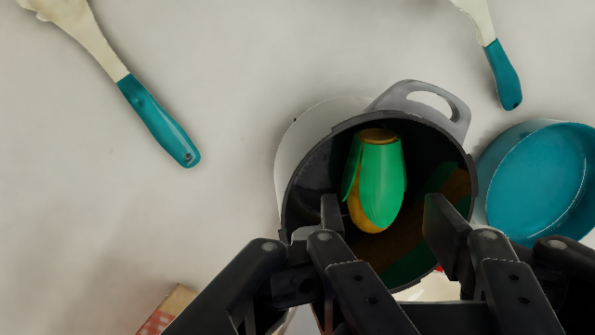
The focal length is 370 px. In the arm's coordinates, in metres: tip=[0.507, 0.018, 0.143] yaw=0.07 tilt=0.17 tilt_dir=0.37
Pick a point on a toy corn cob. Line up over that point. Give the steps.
Toy corn cob: at (380, 167)
Where the gripper would land: (328, 155)
Offset right in the image ≈ 0.026 m
Offset up in the image ≈ 0.000 m
Image right, in the arm's axes = (cos(yaw), sin(yaw)) = (cos(0.07), sin(0.07)) = (0.998, 0.070)
Image up, in the arm's axes = (-sin(yaw), cos(yaw)) = (-0.070, 0.998)
Move = offset right × image right + offset up × image up = 0.026 × (0.998, 0.070) + 0.000 × (-0.070, 0.998) = (0.026, 0.002) m
New position = tip + move = (0.507, 0.018) + (0.026, 0.002) = (0.533, 0.020) m
Length of the move = √(0.026² + 0.002²) = 0.026 m
Lined up already (within 0.02 m)? 0.026 ≥ 0.02, so no
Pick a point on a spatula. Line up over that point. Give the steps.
Spatula: at (504, 68)
Where the gripper would land: (328, 155)
Offset right in the image ≈ 0.123 m
Offset up in the image ≈ 0.060 m
Image right, in the arm's axes = (cos(yaw), sin(yaw)) = (cos(0.07), sin(0.07)) = (0.998, 0.070)
Image up, in the arm's axes = (-sin(yaw), cos(yaw)) = (-0.070, 0.998)
Move = offset right × image right + offset up × image up = 0.123 × (0.998, 0.070) + 0.060 × (-0.070, 0.998) = (0.119, 0.068) m
New position = tip + move = (0.507, 0.018) + (0.119, 0.068) = (0.626, 0.086) m
Length of the move = √(0.119² + 0.068²) = 0.137 m
Lined up already (within 0.02 m)? 0.137 ≥ 0.02, so no
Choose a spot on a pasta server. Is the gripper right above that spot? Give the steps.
Pasta server: at (66, 16)
Where the gripper would land: (328, 155)
Offset right in the image ≈ -0.166 m
Offset up in the image ≈ 0.098 m
Image right, in the arm's axes = (cos(yaw), sin(yaw)) = (cos(0.07), sin(0.07)) = (0.998, 0.070)
Image up, in the arm's axes = (-sin(yaw), cos(yaw)) = (-0.070, 0.998)
Move = offset right × image right + offset up × image up = -0.166 × (0.998, 0.070) + 0.098 × (-0.070, 0.998) = (-0.173, 0.086) m
New position = tip + move = (0.507, 0.018) + (-0.173, 0.086) = (0.334, 0.104) m
Length of the move = √((-0.173)² + 0.086²) = 0.193 m
Lined up (within 0.02 m)? 0.193 ≥ 0.02, so no
